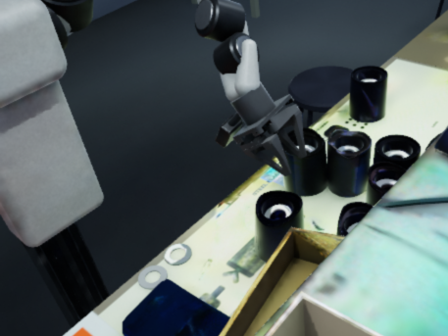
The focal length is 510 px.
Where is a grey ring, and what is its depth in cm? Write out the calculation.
Position in the image: (150, 268)
Endpoints: (140, 285), (164, 267)
Size in the image = √((164 − 140)² + (285 − 267)²) = 30 px
Physical size ≈ 5.8 cm
Depth = focal length × physical size ÷ size in the image = 510 × 5.8 ÷ 30 = 98.6 cm
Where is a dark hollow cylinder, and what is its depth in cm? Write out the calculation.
Position in the image: (356, 168)
Endpoints: (349, 131), (349, 197)
Size in the image = 197 − 131 = 66 px
Physical size ≈ 14.5 cm
Depth = focal length × physical size ÷ size in the image = 510 × 14.5 ÷ 66 = 112.0 cm
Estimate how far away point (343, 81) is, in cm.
204.7
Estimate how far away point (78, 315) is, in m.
1.216
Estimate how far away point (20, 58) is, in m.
0.727
